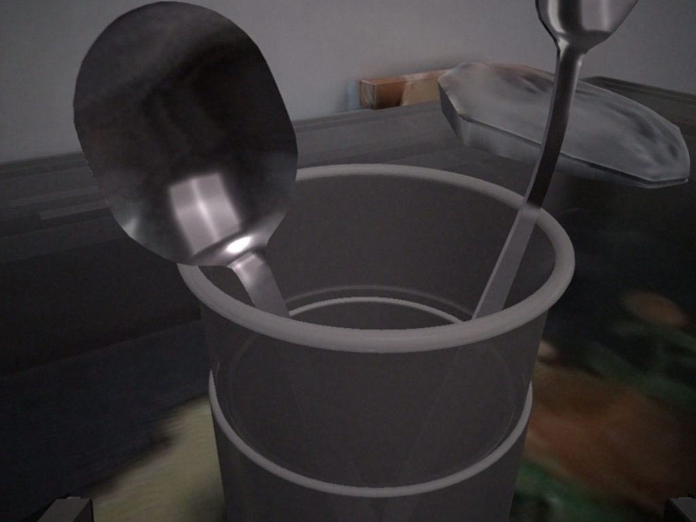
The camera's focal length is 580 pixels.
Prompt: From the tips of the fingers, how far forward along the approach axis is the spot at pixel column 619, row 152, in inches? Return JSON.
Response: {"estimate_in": 13.6}

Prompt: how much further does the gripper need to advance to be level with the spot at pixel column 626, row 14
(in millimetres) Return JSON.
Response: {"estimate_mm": 9}

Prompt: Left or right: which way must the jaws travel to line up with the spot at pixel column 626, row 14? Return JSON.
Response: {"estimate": "right"}

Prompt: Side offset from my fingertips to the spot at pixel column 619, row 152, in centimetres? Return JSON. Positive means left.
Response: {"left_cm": -21.1}

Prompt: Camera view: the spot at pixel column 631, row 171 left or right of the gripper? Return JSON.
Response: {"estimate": "right"}

